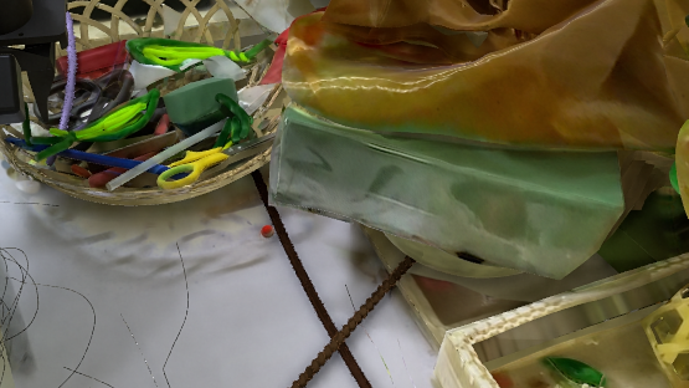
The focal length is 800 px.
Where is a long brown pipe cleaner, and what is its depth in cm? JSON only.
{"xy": [303, 277], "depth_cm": 65.0}
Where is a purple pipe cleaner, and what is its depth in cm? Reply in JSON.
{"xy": [71, 90], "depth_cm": 72.1}
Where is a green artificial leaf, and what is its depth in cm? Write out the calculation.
Position in the image: (592, 378)
Endpoints: (548, 356), (599, 382)
Apparent size = sqrt((599 - 548)^2 + (382 - 356)^2) = 57 px
True size ≈ 4.1 cm
Depth = focal length * true size / apparent size = 800 * 4.1 / 57 = 57.5 cm
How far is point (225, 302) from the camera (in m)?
0.642
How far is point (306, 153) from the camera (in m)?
0.545
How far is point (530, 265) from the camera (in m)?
0.579
